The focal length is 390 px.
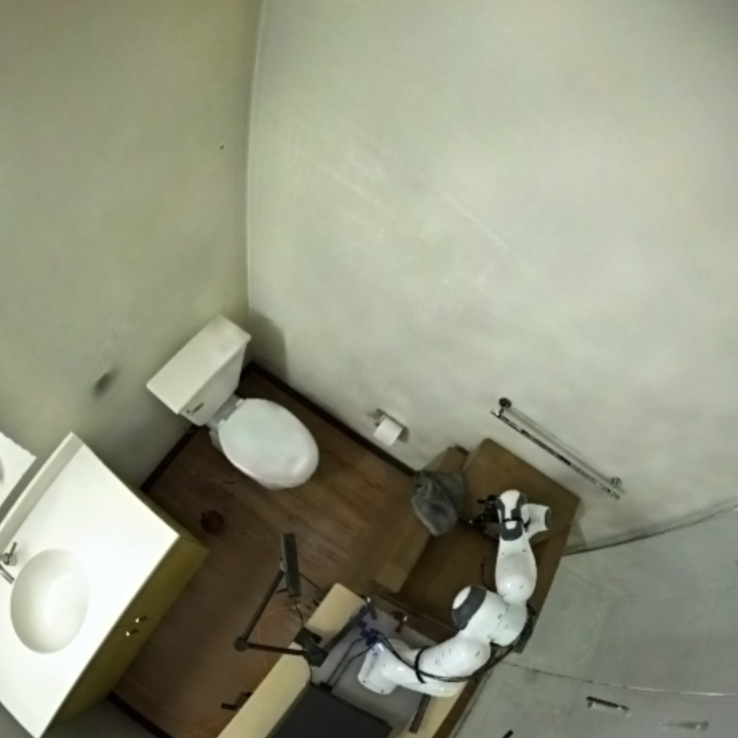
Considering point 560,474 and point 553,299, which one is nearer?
point 553,299

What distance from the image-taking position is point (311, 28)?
77.5cm

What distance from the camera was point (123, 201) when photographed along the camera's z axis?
87.9 cm

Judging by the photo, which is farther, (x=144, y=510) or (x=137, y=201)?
(x=144, y=510)

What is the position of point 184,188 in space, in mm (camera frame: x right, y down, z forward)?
(-587, -573, 1067)

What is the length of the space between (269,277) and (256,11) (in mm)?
1119

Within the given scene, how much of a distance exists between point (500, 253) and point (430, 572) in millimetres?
1429

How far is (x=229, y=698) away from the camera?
147.9cm

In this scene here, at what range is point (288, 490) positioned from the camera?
85.24 inches

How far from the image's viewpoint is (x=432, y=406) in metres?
1.720

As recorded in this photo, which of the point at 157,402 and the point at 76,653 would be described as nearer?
the point at 76,653

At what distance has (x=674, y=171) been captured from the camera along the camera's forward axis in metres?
0.589

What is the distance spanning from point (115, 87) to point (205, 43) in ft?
0.926

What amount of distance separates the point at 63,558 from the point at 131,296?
1.049 metres

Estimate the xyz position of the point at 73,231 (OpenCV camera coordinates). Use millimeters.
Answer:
(-765, -363, 779)

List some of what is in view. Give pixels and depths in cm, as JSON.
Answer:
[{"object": "grey towel", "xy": [428, 506], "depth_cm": 153.7}]

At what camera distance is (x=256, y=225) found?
1.487 metres

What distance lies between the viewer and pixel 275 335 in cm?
203.5
